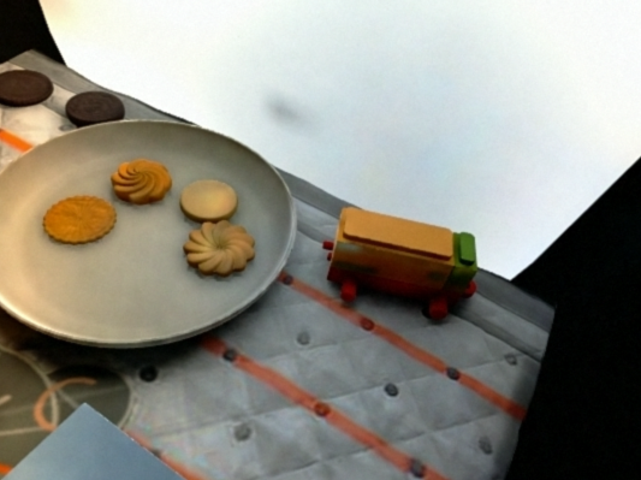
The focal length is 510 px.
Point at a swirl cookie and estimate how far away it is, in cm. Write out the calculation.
Pixel: (153, 184)
Opposite edges: (114, 188), (169, 175)
Span in the image = sqrt((169 - 114)^2 + (188 - 175)^2) = 57 px
True span ≈ 3.8 cm
Depth = focal length * true span / span in the image = 510 * 3.8 / 57 = 34.0 cm
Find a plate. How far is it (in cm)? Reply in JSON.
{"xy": [123, 270], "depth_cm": 32.2}
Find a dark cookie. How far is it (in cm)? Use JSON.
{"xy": [29, 82], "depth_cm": 41.7}
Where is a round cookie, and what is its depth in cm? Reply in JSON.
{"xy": [83, 225], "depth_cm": 33.4}
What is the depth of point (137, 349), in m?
0.293
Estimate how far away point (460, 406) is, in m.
0.310
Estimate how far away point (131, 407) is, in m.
0.270
